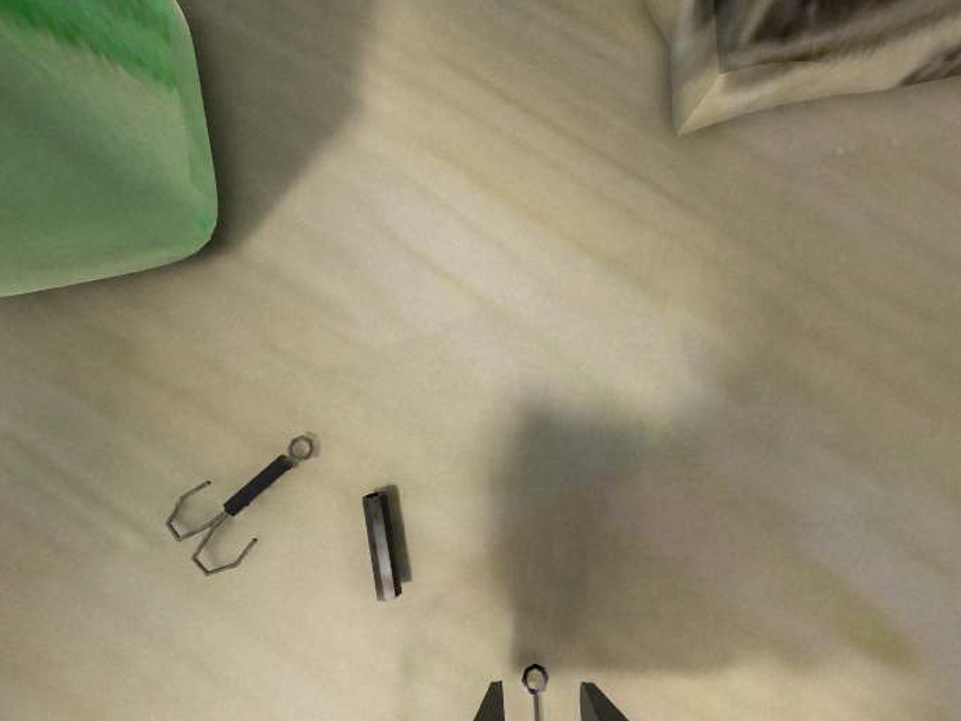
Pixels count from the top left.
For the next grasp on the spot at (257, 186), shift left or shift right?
Left
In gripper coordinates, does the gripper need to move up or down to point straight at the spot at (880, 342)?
Up
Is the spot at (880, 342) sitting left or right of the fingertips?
Right
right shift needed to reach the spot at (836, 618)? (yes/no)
Yes
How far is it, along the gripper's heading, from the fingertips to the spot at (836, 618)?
~8mm
